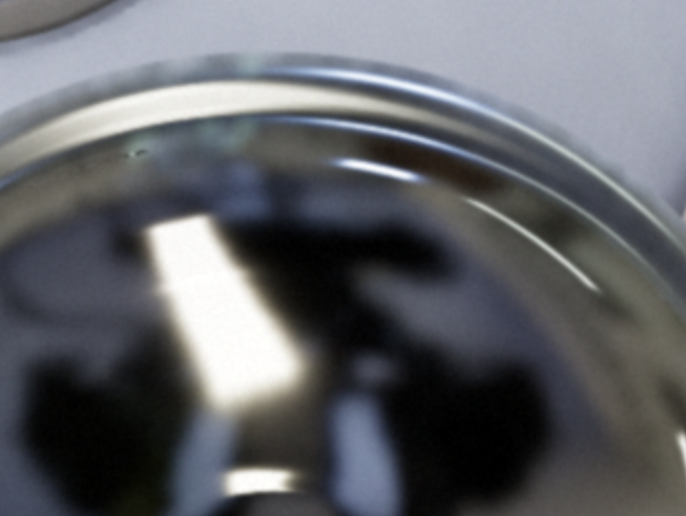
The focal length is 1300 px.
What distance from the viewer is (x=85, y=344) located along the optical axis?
0.10 metres

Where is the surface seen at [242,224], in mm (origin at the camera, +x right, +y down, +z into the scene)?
(-7, -2, 97)

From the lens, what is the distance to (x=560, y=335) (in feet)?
0.33

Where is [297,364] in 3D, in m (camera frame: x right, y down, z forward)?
(-0.003, 0.008, 0.099)

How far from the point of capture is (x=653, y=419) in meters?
0.10

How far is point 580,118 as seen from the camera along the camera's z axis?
193 mm

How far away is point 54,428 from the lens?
0.10m

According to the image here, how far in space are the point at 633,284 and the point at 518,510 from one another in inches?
0.80

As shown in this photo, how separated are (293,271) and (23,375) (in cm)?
2.3

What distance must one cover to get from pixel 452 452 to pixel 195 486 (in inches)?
0.81

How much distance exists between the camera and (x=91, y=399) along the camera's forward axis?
0.10 meters

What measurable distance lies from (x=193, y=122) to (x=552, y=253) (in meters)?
0.03

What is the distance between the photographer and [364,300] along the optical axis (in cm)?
9.8

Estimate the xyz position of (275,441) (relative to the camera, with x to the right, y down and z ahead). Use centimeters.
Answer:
(-0.5, 1.4, 10.1)

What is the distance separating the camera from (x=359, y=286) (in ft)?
0.32

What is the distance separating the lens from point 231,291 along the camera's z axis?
9.8 centimetres

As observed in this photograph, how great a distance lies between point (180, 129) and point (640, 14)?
107 mm
